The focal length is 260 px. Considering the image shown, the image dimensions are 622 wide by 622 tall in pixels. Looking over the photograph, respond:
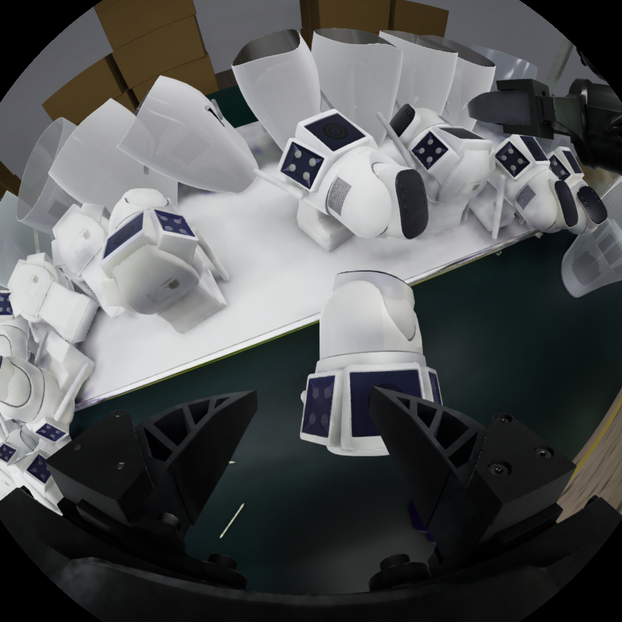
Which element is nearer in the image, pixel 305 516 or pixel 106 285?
pixel 106 285

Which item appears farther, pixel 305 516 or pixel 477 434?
pixel 305 516

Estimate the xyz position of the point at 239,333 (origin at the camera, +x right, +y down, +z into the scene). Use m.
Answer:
(-0.091, 0.028, 0.318)

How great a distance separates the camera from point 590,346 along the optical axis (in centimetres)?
29.1

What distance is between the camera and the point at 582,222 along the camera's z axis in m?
0.226

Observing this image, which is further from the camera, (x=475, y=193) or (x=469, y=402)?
(x=469, y=402)

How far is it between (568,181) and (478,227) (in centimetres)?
19.7

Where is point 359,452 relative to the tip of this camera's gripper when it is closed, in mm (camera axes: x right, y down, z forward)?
(31, 50, 31)

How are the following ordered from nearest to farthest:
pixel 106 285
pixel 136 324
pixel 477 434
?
pixel 477 434 → pixel 106 285 → pixel 136 324

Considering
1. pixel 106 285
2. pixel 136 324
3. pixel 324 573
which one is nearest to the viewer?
pixel 106 285

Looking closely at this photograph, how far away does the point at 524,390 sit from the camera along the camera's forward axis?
0.940 feet

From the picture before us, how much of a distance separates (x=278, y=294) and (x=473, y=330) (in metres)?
0.284

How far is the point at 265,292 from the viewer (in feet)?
1.100

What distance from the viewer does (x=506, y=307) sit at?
1.092 feet

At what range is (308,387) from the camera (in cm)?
19.6

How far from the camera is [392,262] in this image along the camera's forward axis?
34.1 cm

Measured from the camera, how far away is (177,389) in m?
0.320

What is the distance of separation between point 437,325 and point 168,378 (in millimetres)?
390

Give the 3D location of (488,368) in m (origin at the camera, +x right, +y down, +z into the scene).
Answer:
(0.256, 0.083, 0.304)

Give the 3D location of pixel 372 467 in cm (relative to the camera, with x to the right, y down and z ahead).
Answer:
(7.7, 19.5, 27.5)

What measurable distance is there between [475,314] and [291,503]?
0.369m

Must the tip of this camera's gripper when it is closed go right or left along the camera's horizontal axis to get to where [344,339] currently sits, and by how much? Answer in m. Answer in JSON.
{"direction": "right", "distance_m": 0.023}

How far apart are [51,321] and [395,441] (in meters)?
0.458

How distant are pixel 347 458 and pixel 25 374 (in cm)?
44.9

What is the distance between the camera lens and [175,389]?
0.320 m

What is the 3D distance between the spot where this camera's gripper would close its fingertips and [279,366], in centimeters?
21.4

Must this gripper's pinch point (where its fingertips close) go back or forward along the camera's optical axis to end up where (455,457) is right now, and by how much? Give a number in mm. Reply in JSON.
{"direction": "back", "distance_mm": 61}
